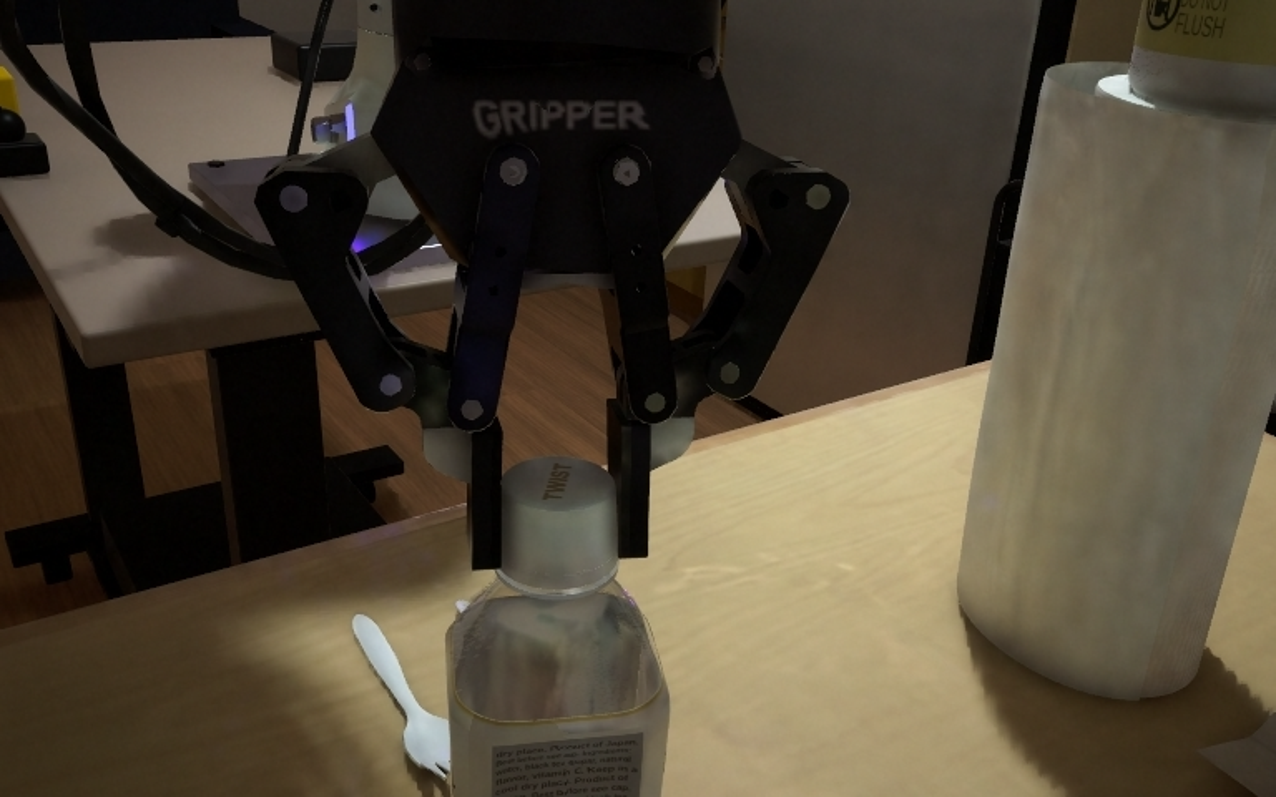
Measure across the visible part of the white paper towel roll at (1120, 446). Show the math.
Physical size ≈ 28.1 cm
Edges: (1077, 690), (1181, 105)
Size in the image = sqrt((1181 - 1077)^2 + (690 - 105)^2) = 594 px
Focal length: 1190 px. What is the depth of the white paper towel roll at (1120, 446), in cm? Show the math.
Distance = focal length * physical size / size in the image = 1190 * 28.1 / 594 = 56.3 cm
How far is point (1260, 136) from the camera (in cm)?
47.1
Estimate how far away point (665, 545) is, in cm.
68.9
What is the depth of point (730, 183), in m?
0.290
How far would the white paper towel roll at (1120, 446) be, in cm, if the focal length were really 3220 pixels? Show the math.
Distance = focal length * physical size / size in the image = 3220 * 28.1 / 594 = 152.3 cm
